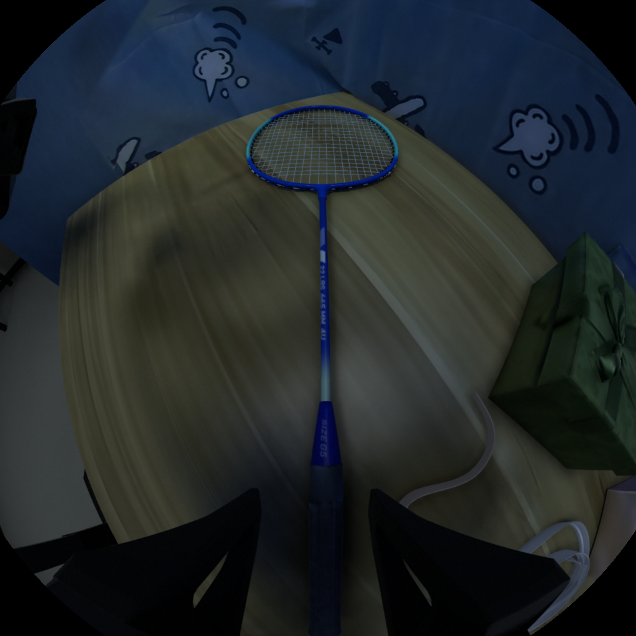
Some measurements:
Query: The blue badminton racket at (323, 587) to pixel (515, 538), how far?
a: 17.9 cm
b: 62.9 cm
c: 117.9 cm
d: 33.6 cm
Result: a: 17.9 cm
Query: Could you check if the blue badminton racket at (323, 587) is closer to the camera than 5 cm?
a: Yes
b: No
Result: b: No
Query: Relative to pixel (515, 538), how far back does pixel (406, 38) sit?
a: 8.1 cm
b: 5.1 cm
Result: a: 8.1 cm
